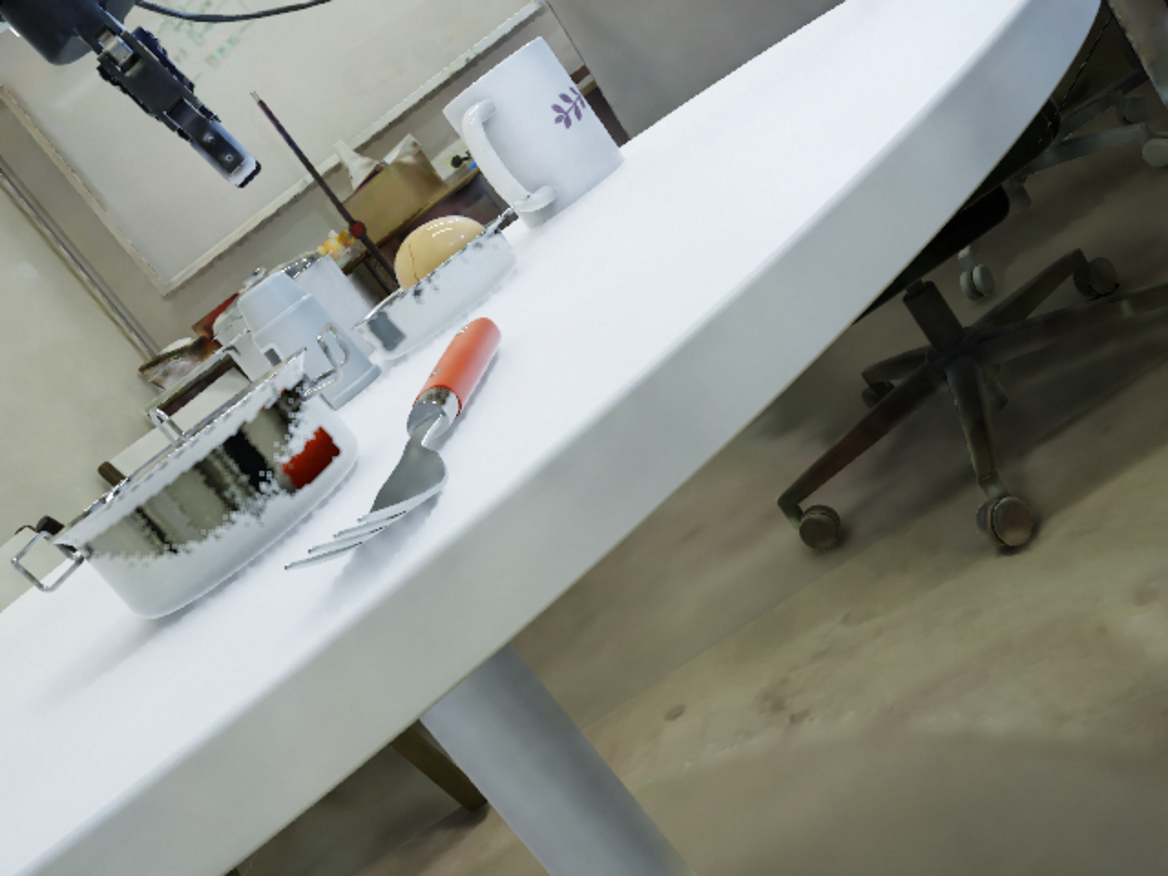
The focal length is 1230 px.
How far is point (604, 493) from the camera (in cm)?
25.1
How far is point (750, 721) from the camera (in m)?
1.639
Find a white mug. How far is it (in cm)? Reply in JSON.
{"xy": [515, 141], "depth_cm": 78.5}
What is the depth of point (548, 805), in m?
0.693
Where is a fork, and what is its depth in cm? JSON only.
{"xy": [473, 360], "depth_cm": 37.5}
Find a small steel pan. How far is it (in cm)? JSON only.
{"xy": [480, 261], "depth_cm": 62.1}
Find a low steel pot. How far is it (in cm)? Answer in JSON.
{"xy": [230, 479], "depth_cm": 36.1}
